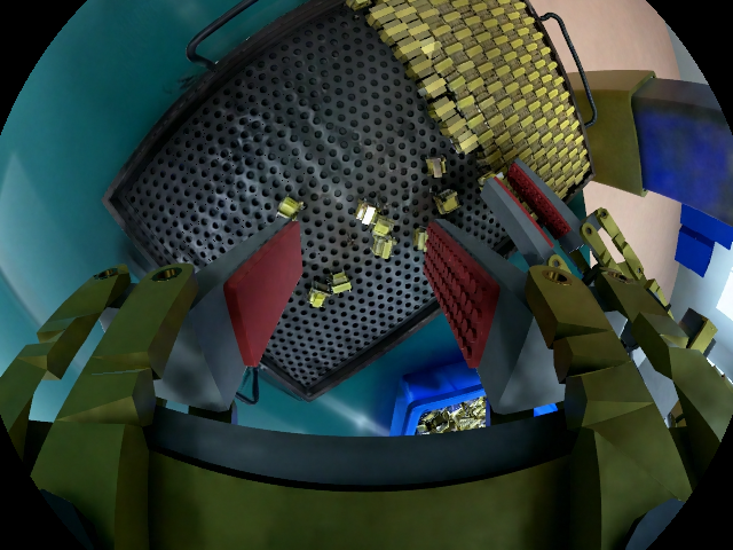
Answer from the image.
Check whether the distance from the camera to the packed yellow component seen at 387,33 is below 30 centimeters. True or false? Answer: true
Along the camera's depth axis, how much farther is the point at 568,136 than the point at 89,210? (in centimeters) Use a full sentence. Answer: The point at 568,136 sits deeper in the scene than the point at 89,210, by 4.9 centimeters.
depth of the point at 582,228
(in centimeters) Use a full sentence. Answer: The camera sees the point at 582,228 at a depth of 12.4 centimeters.
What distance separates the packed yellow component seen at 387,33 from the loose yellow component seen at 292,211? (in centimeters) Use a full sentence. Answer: Taking depth into account, the packed yellow component seen at 387,33 and the loose yellow component seen at 292,211 are 14.3 centimeters apart.
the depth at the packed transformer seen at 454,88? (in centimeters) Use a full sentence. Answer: The depth at the packed transformer seen at 454,88 is 15.8 centimeters.
